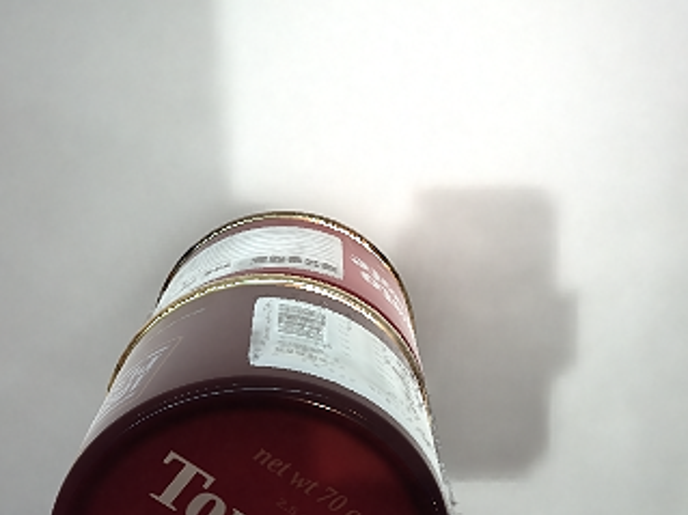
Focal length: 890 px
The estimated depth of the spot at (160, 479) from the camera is 11.2 cm.
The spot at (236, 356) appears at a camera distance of 11.5 cm.
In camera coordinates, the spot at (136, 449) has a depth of 11.1 cm.
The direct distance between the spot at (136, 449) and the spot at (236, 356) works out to 1.6 cm.
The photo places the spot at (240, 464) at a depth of 11.2 cm.
